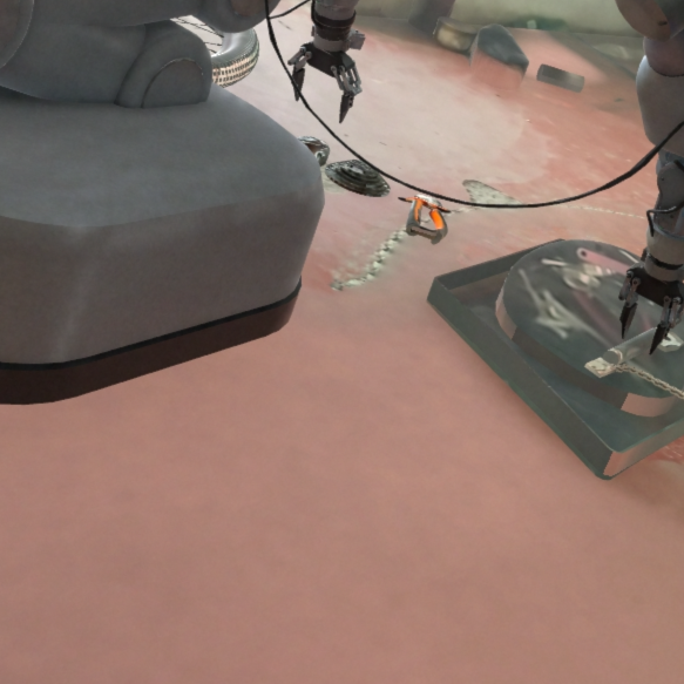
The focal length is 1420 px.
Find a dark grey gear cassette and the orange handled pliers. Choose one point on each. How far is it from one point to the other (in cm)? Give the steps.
Dark grey gear cassette: pixel (366, 180), depth ≈ 239.3 cm
Orange handled pliers: pixel (439, 235), depth ≈ 228.7 cm
Difference in the image plane ≈ 16.0 cm
Depth difference = 239.3 - 228.7 = 10.6 cm
Straight-line distance = √(difference in the image plane² + depth difference²) = √(16.0² + 10.6²) = 19.2 cm
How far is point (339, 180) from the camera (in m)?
2.386
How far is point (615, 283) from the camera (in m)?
2.301
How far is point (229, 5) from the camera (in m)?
1.656
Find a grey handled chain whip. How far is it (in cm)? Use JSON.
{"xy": [627, 352], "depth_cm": 201.1}
